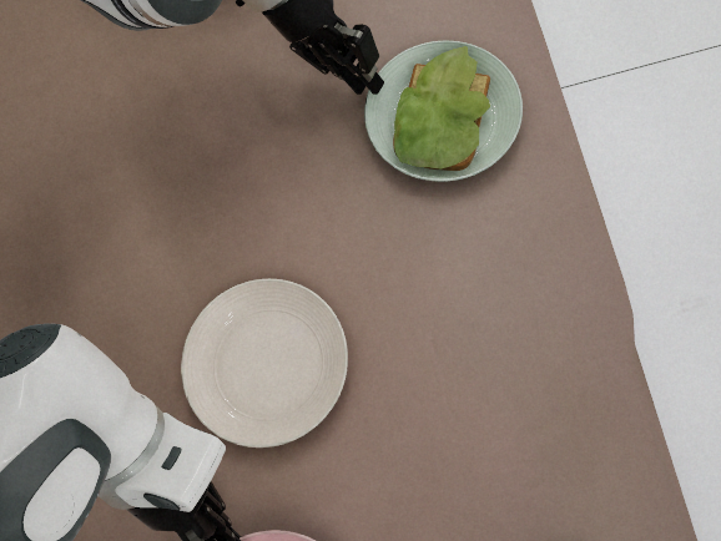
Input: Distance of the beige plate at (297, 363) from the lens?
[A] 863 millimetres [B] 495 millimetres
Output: [A]
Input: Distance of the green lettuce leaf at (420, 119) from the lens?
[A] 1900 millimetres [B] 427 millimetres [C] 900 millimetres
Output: [C]
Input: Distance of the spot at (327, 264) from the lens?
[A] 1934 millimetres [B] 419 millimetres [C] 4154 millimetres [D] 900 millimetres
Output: [D]
